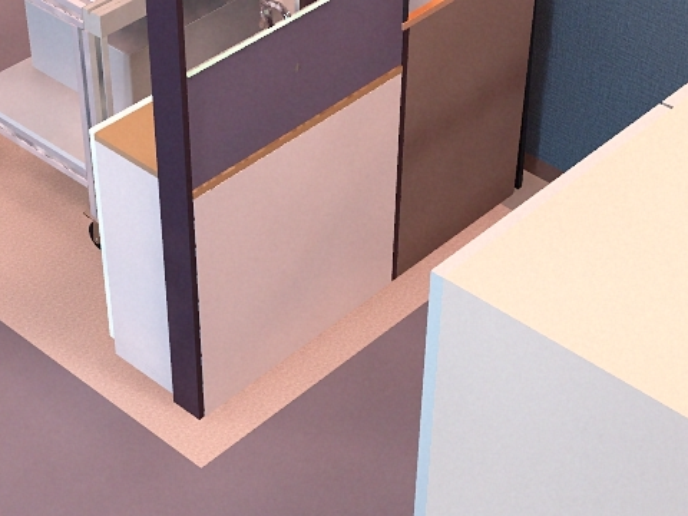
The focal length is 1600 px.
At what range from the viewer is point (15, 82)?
2.859 m

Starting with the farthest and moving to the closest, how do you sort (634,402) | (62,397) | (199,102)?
(62,397) > (199,102) > (634,402)

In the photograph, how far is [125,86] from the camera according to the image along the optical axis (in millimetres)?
2719

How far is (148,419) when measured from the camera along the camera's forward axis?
248.5 cm

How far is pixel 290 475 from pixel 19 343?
1.746ft

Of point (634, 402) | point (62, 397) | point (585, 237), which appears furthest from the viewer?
point (62, 397)

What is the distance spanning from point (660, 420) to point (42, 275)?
4.768 feet

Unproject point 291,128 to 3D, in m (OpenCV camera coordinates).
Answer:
(-0.076, -0.189, 2.327)

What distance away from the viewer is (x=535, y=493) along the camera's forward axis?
1747 millimetres

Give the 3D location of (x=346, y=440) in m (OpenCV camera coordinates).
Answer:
(0.003, 0.281, 2.458)

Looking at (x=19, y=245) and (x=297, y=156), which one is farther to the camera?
(x=19, y=245)

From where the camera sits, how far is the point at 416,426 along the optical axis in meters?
2.485

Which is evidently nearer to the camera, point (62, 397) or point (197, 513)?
point (197, 513)

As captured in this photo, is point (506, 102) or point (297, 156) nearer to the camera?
point (297, 156)

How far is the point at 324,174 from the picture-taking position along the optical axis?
244.0 cm

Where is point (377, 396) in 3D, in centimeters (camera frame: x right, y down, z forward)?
(5.3, 21.9, 253.4)

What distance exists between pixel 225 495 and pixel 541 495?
743 mm

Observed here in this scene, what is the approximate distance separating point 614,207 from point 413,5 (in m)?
0.765

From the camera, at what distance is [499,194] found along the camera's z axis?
2.906 metres

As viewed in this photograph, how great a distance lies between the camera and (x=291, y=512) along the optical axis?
2.345 meters

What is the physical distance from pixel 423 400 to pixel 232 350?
0.704m

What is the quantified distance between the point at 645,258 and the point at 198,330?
33.90 inches

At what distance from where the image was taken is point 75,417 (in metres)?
2.484
